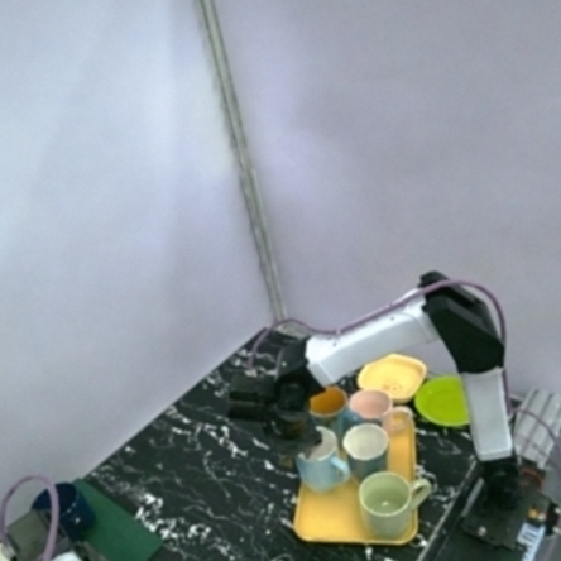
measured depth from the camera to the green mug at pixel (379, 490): 0.828 m
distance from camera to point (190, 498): 0.954 m
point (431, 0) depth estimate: 0.857 m
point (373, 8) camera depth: 0.923 m
